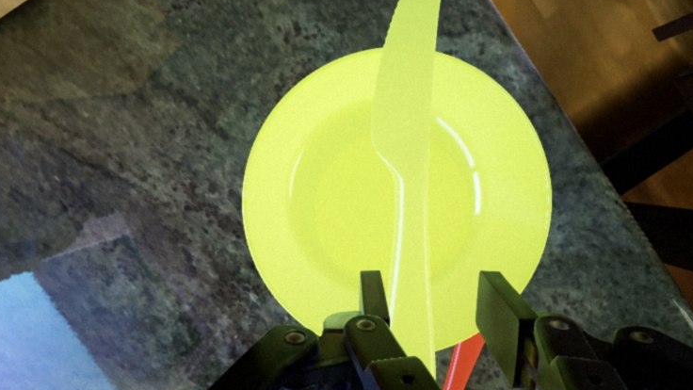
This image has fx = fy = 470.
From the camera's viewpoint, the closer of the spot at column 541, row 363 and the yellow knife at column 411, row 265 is the spot at column 541, row 363.
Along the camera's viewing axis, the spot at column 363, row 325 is 121 mm out.
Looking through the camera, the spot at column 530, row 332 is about 131 mm away.
